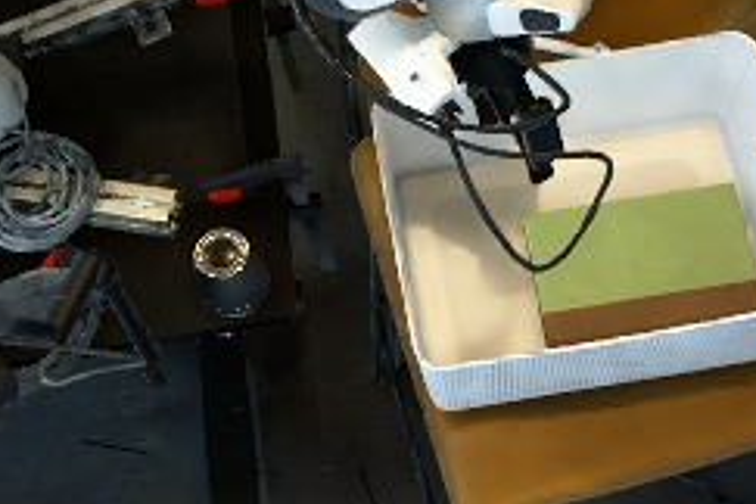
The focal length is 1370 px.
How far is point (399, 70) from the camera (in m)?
1.10
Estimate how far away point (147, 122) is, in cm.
154.7
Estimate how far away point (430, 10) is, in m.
1.10
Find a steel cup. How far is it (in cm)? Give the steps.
Location: (238, 290)
Edges: (220, 230), (241, 313)
Span in the image = sqrt((241 - 220)^2 + (313 - 230)^2) = 86 px
Physical span: about 9.1 cm
Distance from the camera = focal length * physical span / span in the image = 1370 * 9.1 / 86 = 145.0 cm
